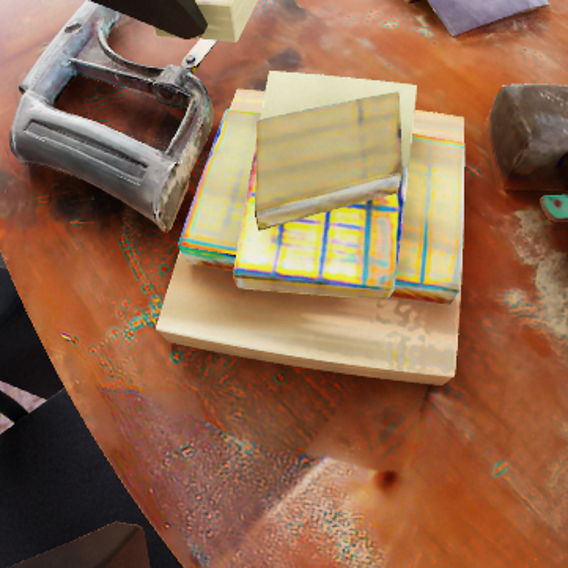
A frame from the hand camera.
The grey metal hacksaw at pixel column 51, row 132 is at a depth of 9 inches.
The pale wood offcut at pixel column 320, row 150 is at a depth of 7 inches.
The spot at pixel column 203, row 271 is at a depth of 8 inches.
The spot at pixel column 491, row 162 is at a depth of 10 inches.
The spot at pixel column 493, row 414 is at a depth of 8 inches.
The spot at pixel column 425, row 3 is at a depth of 12 inches.
